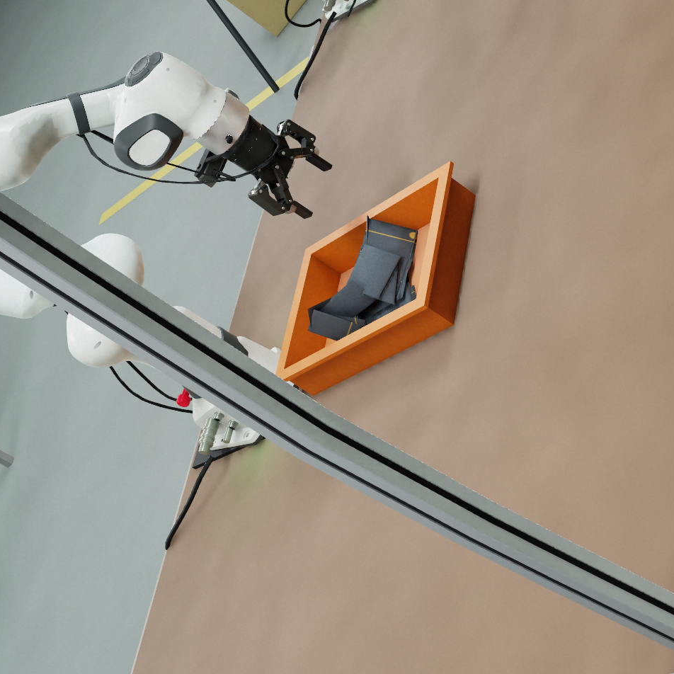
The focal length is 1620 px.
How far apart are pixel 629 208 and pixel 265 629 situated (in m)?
0.812

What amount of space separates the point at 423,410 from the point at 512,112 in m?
0.549

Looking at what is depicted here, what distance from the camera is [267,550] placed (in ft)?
8.237

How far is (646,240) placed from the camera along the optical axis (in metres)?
2.151

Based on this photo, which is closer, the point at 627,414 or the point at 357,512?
the point at 627,414

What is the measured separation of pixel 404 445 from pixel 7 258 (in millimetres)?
1098

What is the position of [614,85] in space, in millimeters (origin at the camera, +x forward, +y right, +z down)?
(2408, 410, -373)

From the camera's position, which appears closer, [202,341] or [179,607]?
[202,341]

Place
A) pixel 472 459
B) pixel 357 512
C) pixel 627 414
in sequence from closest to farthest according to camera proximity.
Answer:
1. pixel 627 414
2. pixel 472 459
3. pixel 357 512

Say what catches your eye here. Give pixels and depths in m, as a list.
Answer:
- tub (390, 335): 2.469 m

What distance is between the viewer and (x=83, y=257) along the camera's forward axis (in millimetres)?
1378

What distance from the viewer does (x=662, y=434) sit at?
1930 mm

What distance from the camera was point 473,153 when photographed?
2638mm

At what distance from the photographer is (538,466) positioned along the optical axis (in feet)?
6.842

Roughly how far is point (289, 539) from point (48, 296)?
1159 mm

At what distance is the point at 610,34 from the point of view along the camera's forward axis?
8.171 feet

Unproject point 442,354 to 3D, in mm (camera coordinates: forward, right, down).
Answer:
(2403, 156, 26)

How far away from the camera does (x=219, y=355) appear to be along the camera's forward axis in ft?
4.763
